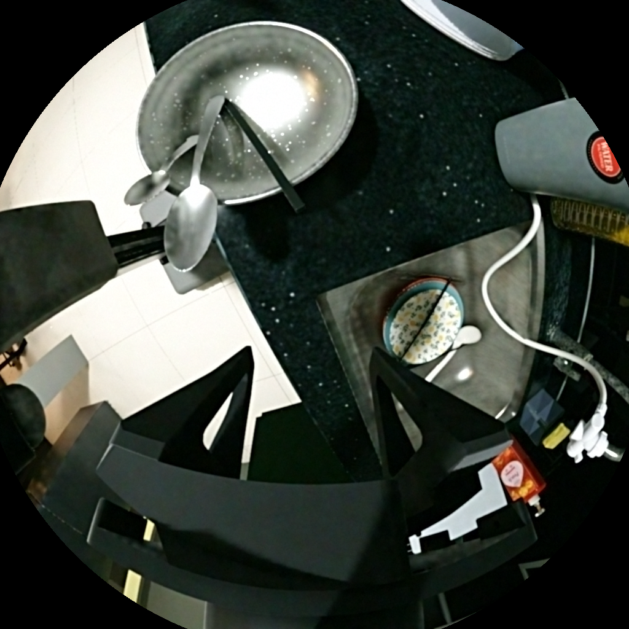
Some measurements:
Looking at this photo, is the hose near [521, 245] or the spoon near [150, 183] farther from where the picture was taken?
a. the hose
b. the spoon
a. the hose
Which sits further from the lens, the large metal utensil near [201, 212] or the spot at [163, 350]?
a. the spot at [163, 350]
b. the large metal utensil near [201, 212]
a. the spot at [163, 350]
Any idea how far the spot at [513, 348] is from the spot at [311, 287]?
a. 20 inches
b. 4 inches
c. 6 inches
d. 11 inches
a. 20 inches
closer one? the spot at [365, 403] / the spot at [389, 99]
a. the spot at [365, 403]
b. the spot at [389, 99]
b. the spot at [389, 99]
